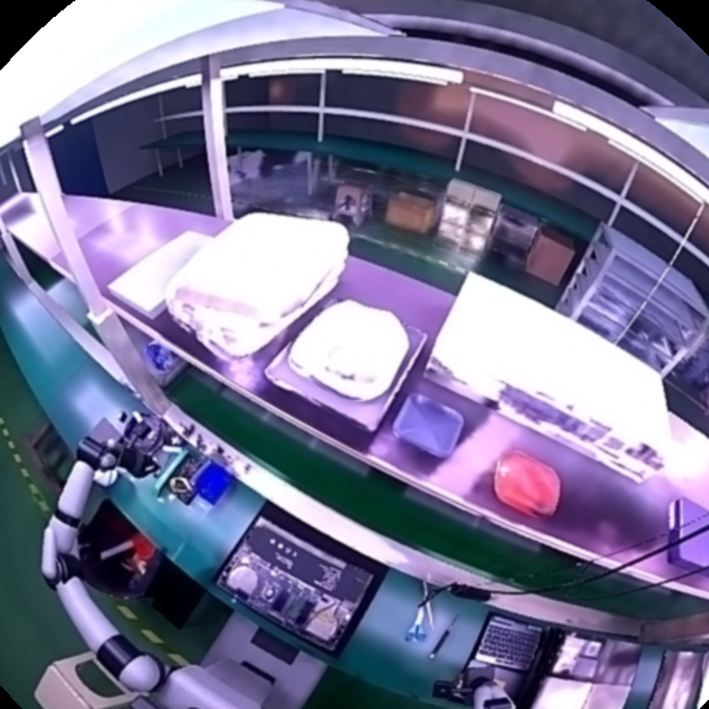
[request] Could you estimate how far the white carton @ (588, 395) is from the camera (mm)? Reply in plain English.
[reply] From the lens, the white carton @ (588, 395) is about 453 mm away.
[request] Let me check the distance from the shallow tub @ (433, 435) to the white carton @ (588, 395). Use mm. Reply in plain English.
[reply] The actual distance between the shallow tub @ (433, 435) and the white carton @ (588, 395) is close to 287 mm.
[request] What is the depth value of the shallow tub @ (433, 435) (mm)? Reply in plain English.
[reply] Relative to the camera, the shallow tub @ (433, 435) sits at a depth of 477 mm.
